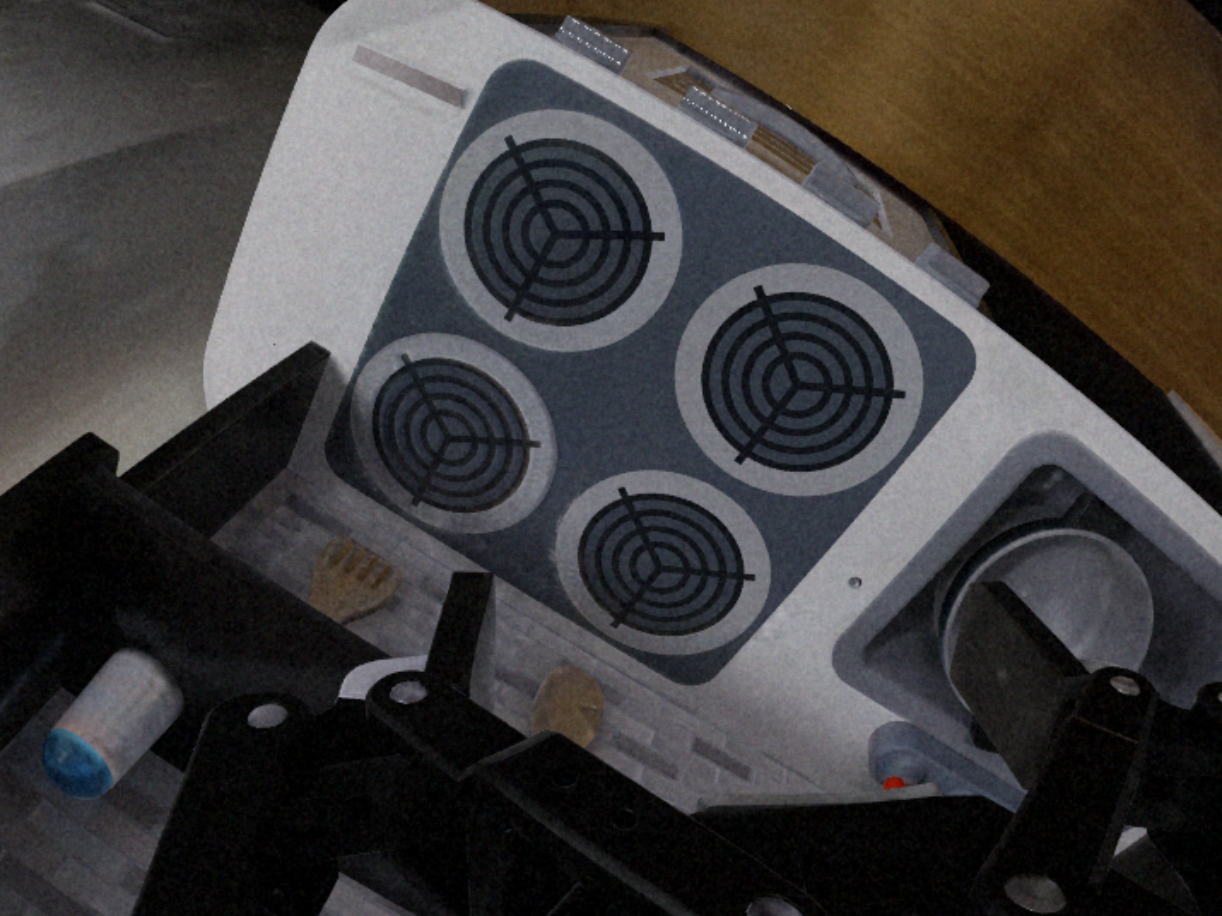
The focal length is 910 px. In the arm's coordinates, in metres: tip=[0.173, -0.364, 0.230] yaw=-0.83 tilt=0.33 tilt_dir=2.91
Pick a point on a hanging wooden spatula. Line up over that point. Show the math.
Hanging wooden spatula: at (373, 585)
Where the gripper would land: (791, 263)
Error right in the image ≈ -0.189 m
Error up in the image ≈ -0.177 m
Image right, in the arm's axes = (cos(yaw), sin(yaw)) = (cos(-0.83), sin(-0.83)) = (0.675, -0.738)
Image up, in the arm's axes = (-sin(yaw), cos(yaw)) = (0.738, 0.675)
Move = error right × image right + error up × image up = -0.189 × (0.675, -0.738) + (-0.177) × (0.738, 0.675) = (-0.258, 0.020) m
Target = tip + move = (0.173, -0.364) + (-0.258, 0.020) = (-0.085, -0.344) m
Distance to move = √((-0.258)² + 0.020²) = 0.259 m
Lined up before moving (within 0.02 m)? 0.259 ≥ 0.02, so no
